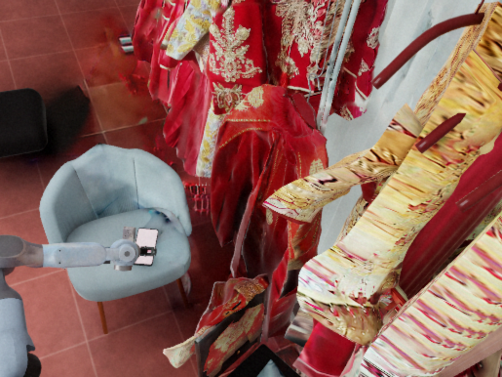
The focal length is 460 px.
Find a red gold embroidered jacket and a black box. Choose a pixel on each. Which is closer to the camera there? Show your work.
Red gold embroidered jacket: at (242, 287), depth ≈ 147.6 cm
Black box: at (19, 130), depth ≈ 257.3 cm
Compare the depths: 147.6 < 257.3
Closer to the camera: red gold embroidered jacket
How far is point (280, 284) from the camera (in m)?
1.520
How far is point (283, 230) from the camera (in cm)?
151.7
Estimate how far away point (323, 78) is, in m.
1.524
